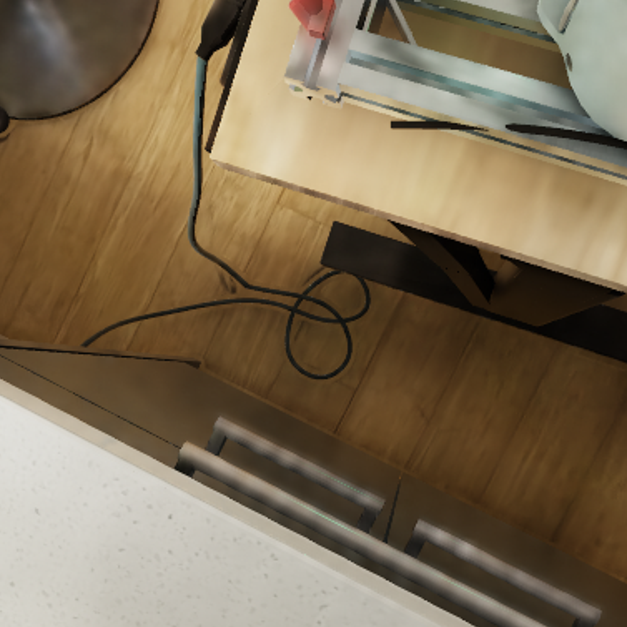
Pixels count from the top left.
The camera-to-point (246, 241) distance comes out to 5 feet.
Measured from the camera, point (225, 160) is 2 feet away.
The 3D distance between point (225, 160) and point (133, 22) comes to 3 feet.
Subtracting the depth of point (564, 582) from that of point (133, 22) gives 2 feet.
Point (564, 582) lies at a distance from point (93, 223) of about 3 feet.
